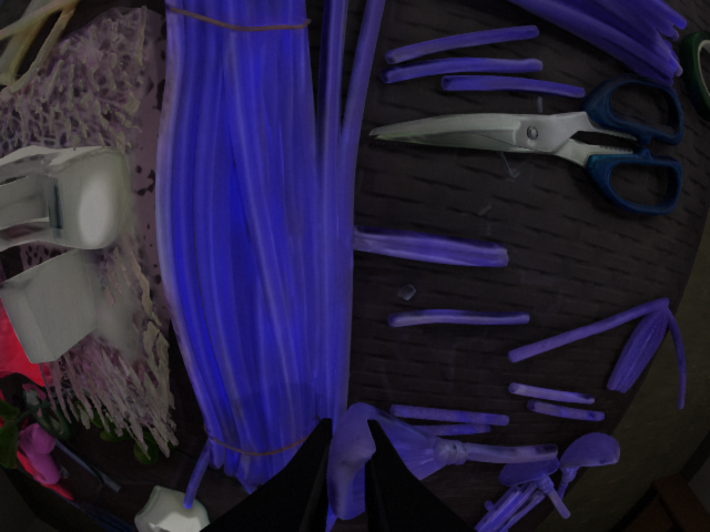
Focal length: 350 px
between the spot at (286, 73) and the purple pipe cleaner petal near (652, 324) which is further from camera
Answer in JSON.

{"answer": "purple pipe cleaner petal near (652, 324)"}

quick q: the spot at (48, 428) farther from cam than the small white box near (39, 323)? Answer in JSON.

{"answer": true}

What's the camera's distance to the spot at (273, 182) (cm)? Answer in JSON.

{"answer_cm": 12.5}

